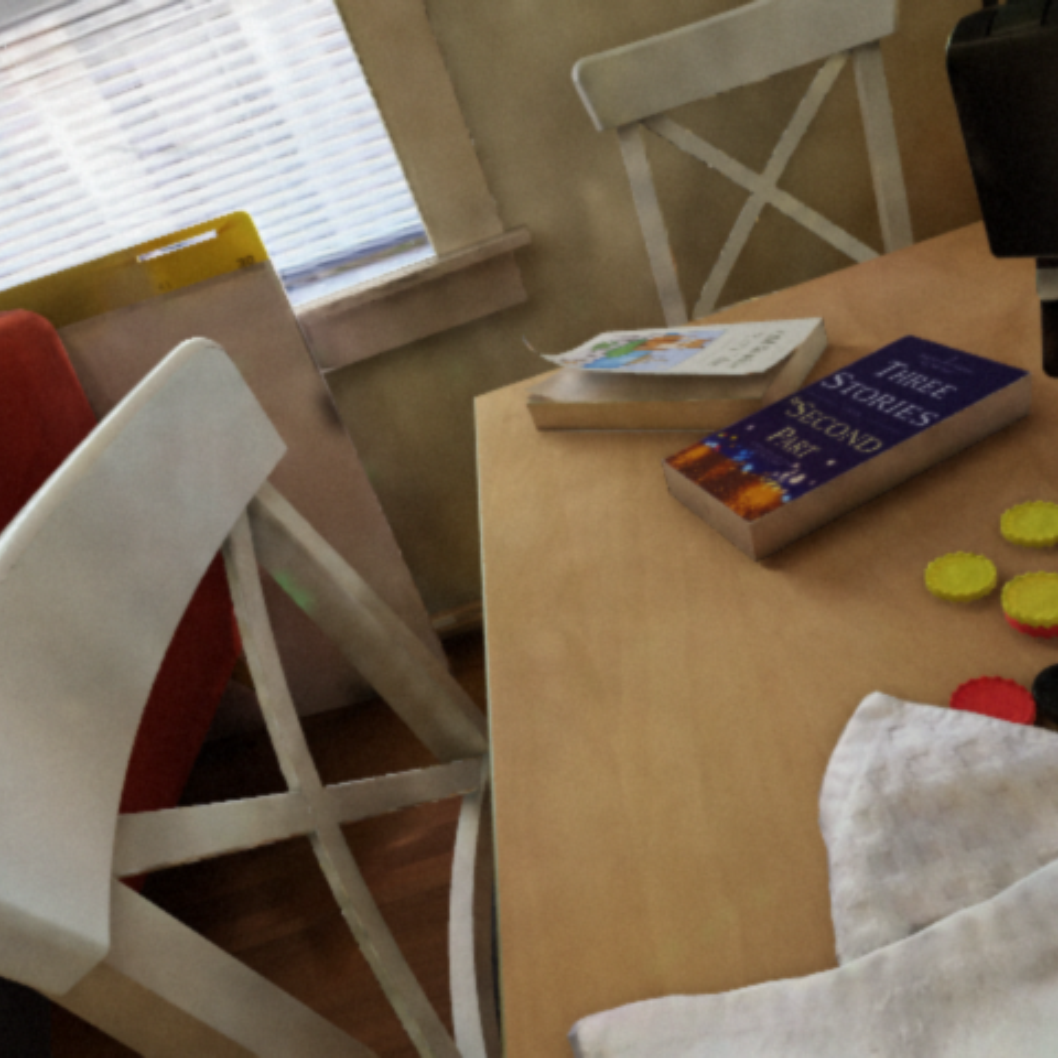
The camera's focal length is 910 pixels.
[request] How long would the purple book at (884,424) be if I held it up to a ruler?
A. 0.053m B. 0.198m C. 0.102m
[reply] B.
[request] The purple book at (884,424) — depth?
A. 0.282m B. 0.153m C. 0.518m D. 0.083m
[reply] C.
